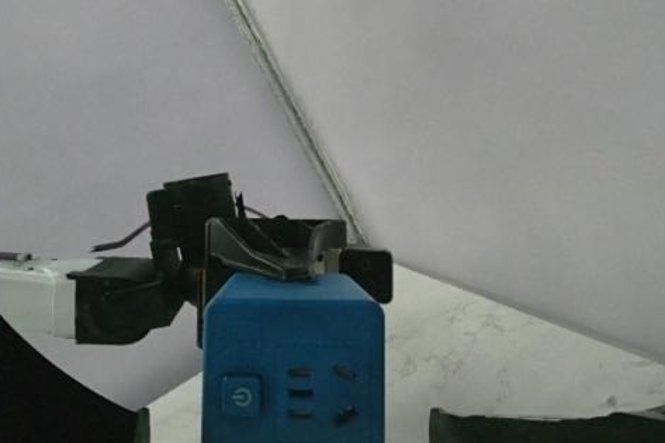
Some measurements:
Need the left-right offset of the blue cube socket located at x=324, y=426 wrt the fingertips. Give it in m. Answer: 0.012m to the right
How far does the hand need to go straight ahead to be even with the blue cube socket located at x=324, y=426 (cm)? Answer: Approx. 0.6cm
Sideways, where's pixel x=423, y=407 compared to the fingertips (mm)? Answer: 129mm to the right
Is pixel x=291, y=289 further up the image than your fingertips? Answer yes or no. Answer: Yes
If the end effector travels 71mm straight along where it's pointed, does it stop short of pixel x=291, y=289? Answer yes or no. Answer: No
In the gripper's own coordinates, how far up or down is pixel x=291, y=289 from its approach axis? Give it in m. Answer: 0.021m up
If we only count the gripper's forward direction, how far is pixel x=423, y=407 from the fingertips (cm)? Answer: Approx. 19.4cm
